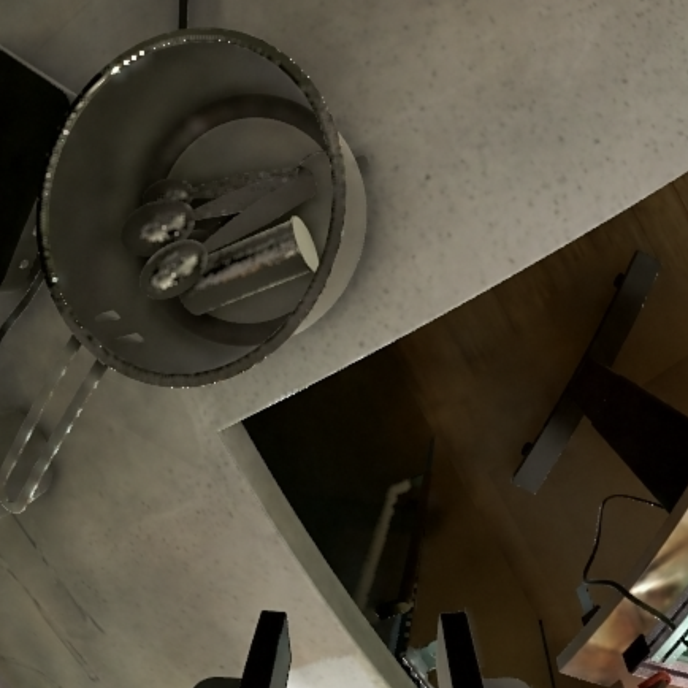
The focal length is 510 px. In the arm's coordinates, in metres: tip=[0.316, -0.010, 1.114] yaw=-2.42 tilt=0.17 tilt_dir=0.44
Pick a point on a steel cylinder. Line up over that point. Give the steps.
Steel cylinder: at (289, 248)
Going straight down, the gripper lands at: (441, 314)
Gap right in the picture: about -0.067 m
Gap up in the picture: about 0.116 m
Picture right, in the arm's axes = (cos(yaw), sin(yaw)) = (cos(-2.42), sin(-2.42)) = (-0.751, -0.661)
Picture up, in the arm's axes = (-sin(yaw), cos(yaw)) = (0.661, -0.751)
Move = gap right * picture right + gap up * picture up = -0.067 * (-0.751, -0.661) + 0.116 * (0.661, -0.751) = (0.127, -0.043) m
Goal = tip + move = (0.316, -0.010) + (0.127, -0.043) = (0.443, -0.053) m
Distance to move = sqrt(0.127^2 + (-0.043)^2) = 0.134 m
Lined up to begin with (within 0.02 m)? 0.134 >= 0.02, so no
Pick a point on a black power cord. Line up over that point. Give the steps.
Black power cord: at (184, 0)
Going straight down, the gripper lands at: (441, 314)
Gap right in the picture: about -0.155 m
Gap up in the picture: about 0.291 m
Picture right, in the arm's axes = (cos(yaw), sin(yaw)) = (cos(-2.42), sin(-2.42)) = (-0.751, -0.661)
Picture up, in the arm's axes = (-sin(yaw), cos(yaw)) = (0.661, -0.751)
Move = gap right * picture right + gap up * picture up = -0.155 * (-0.751, -0.661) + 0.291 * (0.661, -0.751) = (0.309, -0.116) m
Goal = tip + move = (0.316, -0.010) + (0.309, -0.116) = (0.625, -0.126) m
Distance to move = sqrt(0.309^2 + (-0.116)^2) = 0.330 m
Lined up to begin with (within 0.02 m)? 0.330 >= 0.02, so no
